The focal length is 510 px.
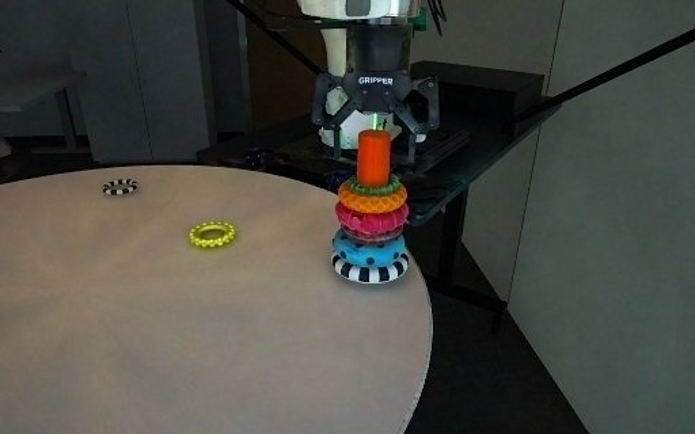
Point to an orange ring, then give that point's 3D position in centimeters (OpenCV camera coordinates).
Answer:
[363, 200], at (1.9, -2.1, 62.4)

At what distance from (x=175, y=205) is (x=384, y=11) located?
1.746ft

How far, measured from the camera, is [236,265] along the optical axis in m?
0.714

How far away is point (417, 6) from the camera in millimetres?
546

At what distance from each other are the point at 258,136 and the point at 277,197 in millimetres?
532

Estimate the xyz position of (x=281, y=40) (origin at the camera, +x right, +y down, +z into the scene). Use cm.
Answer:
(-19.7, -53.1, 152.8)

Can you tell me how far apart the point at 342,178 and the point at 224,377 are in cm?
57.2

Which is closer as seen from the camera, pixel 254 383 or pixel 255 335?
pixel 254 383

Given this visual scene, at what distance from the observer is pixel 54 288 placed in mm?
659

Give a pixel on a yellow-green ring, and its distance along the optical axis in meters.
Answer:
[223,239], 0.762 meters

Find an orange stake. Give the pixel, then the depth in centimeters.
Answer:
(373, 139), 61.0 centimeters

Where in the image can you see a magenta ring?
[376,221]

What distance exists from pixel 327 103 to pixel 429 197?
336mm

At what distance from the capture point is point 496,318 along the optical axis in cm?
217.4

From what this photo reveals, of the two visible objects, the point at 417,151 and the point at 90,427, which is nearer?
the point at 90,427

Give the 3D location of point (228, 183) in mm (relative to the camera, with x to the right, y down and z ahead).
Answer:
(-228, -64, 978)

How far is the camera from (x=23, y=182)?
97.2cm

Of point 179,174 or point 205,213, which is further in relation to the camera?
point 179,174

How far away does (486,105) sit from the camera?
162.7 cm

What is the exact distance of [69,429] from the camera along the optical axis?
0.461m

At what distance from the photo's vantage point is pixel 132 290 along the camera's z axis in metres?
0.656

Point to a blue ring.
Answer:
(349,248)
